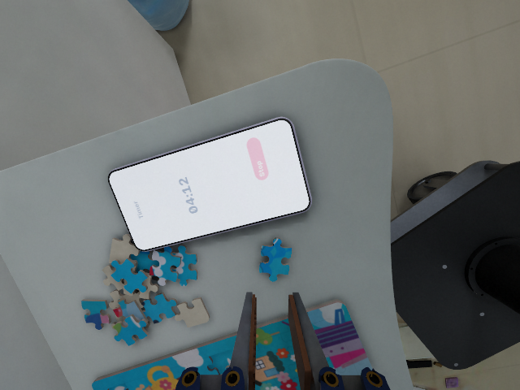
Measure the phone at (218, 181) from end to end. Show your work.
True size: about 16.8 cm
Edge pixels: (118, 207), (302, 161)
Size in the image = sqrt((302 - 118)^2 + (207 - 161)^2) = 190 px
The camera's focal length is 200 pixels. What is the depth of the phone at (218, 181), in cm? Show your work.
Distance from the camera = focal length * true size / size in the image = 200 * 16.8 / 190 = 17.7 cm
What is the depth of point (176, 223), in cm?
17.7
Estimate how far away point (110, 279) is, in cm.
20.2
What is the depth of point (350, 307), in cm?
19.0
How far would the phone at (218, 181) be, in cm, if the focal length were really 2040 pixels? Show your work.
Distance from the camera = focal length * true size / size in the image = 2040 * 16.8 / 190 = 180.4 cm
